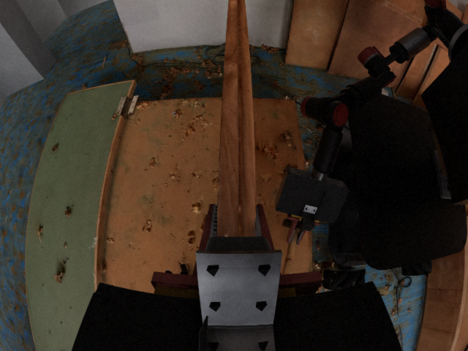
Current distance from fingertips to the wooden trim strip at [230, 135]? 6.1 cm.
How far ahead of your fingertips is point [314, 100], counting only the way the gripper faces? 28.0 cm.
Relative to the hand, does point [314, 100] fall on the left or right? Right.
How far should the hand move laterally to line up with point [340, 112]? 19.8 cm to the right.
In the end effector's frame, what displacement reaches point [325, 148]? 17.2 cm to the right, 2.6 cm down, 21.0 cm forward.
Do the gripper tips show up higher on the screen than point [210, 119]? No.
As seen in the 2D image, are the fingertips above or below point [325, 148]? Below.
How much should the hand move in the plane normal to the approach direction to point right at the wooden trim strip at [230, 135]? 0.4 cm to the left, 5.7 cm up.
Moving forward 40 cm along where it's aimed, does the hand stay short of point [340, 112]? No.
